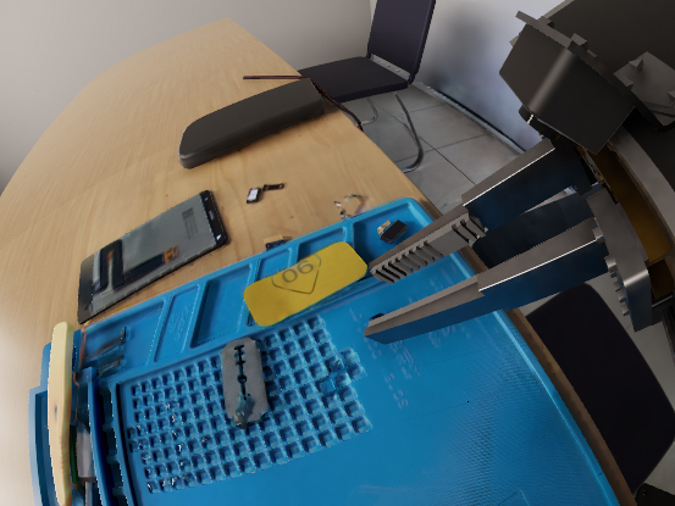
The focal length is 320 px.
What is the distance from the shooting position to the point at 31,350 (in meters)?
0.162

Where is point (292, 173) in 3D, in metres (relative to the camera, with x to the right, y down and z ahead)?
(-0.035, -0.062, 0.239)

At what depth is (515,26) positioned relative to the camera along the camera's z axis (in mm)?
1005

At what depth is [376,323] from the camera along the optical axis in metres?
0.124

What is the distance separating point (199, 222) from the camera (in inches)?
8.38

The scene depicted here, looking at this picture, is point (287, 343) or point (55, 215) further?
point (55, 215)

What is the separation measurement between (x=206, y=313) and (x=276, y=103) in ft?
0.741

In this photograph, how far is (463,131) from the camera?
1.561 meters

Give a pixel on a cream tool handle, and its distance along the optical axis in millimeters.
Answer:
(55, 401), 120 millimeters

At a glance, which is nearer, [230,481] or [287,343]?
[230,481]

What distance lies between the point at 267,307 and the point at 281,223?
6.8 centimetres

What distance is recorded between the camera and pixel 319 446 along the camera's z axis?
12.0cm

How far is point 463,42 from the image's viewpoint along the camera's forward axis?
1.362 metres

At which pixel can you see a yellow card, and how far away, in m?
(325, 266), 0.170 m

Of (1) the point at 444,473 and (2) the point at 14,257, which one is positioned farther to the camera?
(2) the point at 14,257

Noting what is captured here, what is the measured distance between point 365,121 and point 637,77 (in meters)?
1.755

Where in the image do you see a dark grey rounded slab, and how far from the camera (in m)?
(294,103), 0.287 m

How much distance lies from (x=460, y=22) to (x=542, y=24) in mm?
1839

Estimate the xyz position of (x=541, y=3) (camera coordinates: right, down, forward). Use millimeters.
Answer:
(832, -1040, 812)

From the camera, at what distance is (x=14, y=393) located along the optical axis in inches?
5.45

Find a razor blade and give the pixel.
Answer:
(232, 377)
